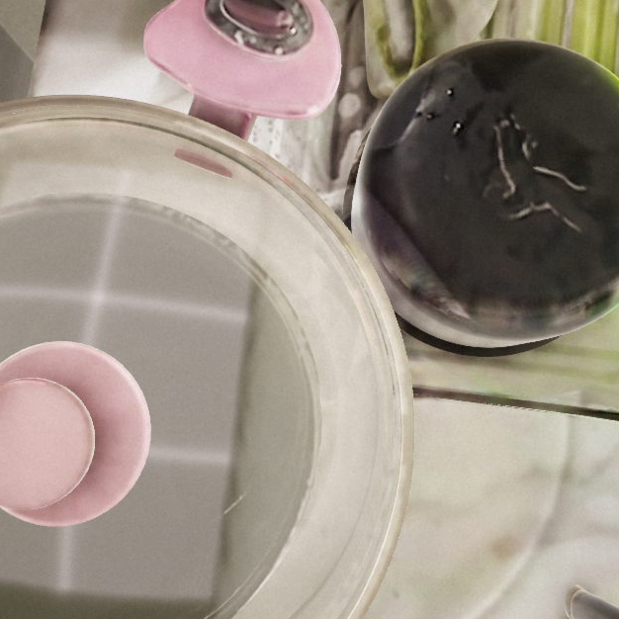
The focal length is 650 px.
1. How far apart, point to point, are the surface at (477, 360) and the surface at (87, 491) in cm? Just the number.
23.5
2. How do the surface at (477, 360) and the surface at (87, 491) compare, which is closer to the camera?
surface at (87, 491)
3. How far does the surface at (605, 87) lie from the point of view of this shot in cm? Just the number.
31.0
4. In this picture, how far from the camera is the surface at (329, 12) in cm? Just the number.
41.0
